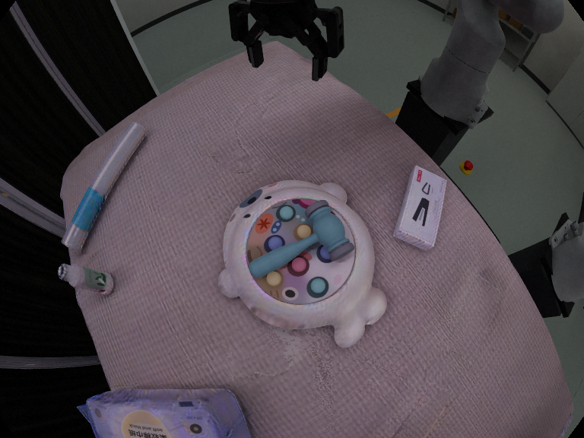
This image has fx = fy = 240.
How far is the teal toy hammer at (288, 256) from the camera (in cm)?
27.8
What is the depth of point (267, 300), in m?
0.276
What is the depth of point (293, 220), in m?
0.312
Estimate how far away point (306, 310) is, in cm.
27.1
